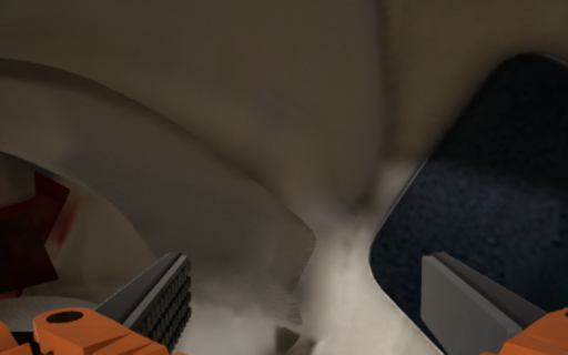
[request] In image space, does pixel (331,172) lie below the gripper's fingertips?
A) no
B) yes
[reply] A
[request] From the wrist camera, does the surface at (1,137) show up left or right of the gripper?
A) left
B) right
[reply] A
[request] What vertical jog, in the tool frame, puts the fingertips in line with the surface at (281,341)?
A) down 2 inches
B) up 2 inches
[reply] A
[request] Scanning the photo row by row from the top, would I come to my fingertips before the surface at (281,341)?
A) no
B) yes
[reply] B
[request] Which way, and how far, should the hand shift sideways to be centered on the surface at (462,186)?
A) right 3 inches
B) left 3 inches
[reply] A
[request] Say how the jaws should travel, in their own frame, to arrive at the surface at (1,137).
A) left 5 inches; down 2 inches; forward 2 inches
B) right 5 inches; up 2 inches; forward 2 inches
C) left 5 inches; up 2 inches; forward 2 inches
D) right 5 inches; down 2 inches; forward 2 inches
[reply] C
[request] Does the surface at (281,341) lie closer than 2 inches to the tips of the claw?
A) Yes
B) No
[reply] B
